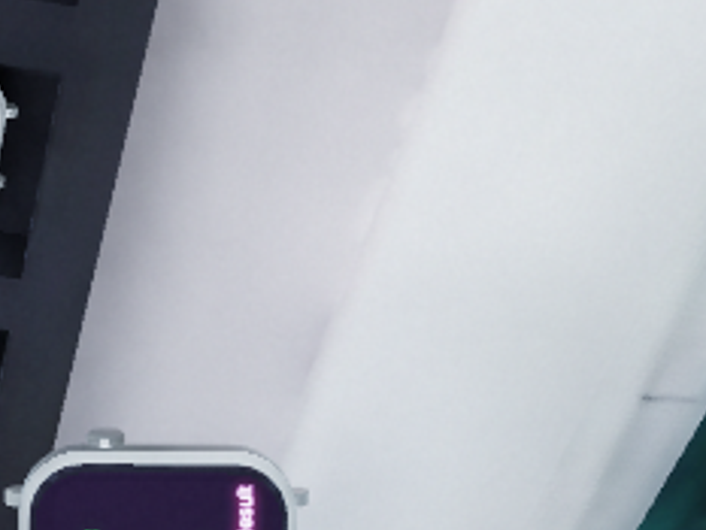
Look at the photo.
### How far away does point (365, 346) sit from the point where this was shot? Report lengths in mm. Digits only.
341

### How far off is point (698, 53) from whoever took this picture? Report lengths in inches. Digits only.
12.2

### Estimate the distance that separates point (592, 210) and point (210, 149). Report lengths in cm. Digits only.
10.1

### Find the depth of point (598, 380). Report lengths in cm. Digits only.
36.0

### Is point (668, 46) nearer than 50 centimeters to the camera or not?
yes

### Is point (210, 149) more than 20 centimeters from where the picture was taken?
yes

